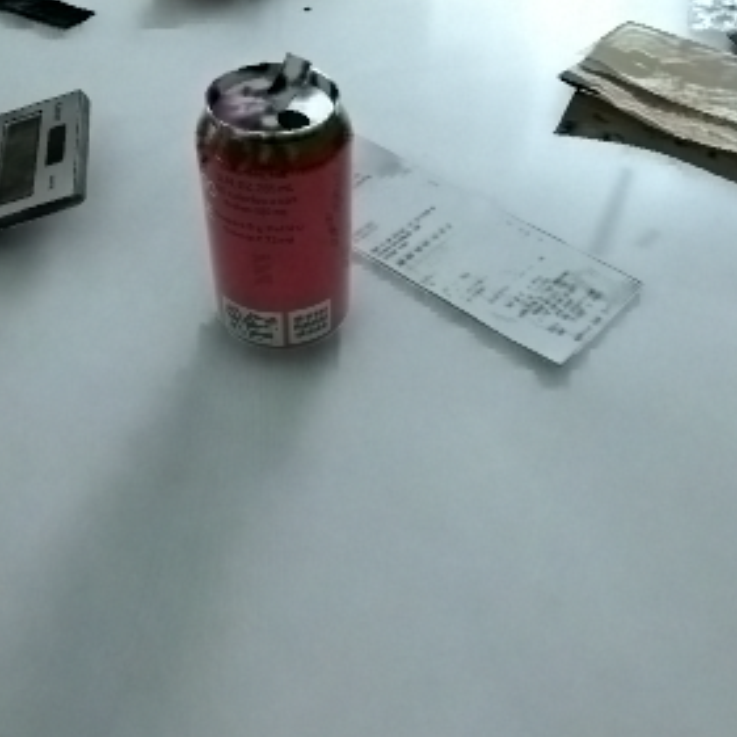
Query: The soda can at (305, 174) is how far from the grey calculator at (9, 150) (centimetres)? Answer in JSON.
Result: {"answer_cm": 23.5}
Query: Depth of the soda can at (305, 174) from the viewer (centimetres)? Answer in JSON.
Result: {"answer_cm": 37.7}
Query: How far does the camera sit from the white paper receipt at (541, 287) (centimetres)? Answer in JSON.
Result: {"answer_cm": 48.7}
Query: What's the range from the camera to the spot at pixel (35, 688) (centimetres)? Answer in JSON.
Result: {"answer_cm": 34.9}
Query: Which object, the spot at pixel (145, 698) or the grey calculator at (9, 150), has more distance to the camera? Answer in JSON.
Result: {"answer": "grey calculator at (9, 150)"}
